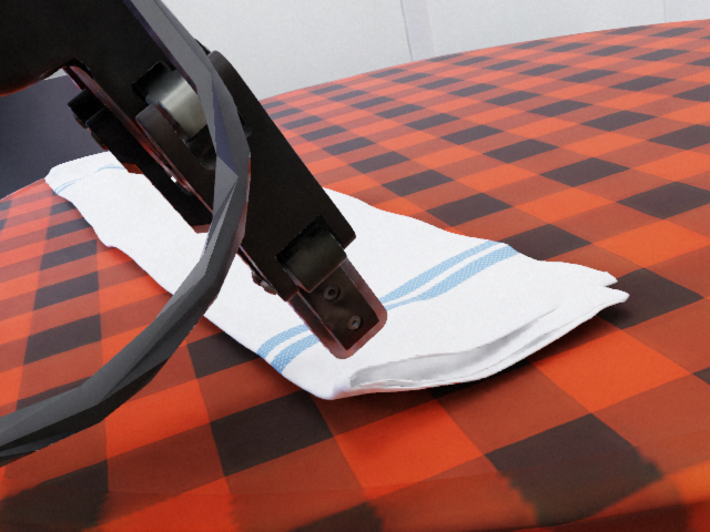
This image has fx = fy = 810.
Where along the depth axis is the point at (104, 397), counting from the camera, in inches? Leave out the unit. 3.8
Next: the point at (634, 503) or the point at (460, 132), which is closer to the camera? point at (634, 503)
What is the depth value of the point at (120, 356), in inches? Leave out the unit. 4.0
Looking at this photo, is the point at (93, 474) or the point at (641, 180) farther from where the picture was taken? point at (641, 180)
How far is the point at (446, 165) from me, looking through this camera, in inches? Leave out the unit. 23.0
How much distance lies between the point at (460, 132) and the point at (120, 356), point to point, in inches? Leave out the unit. 23.2
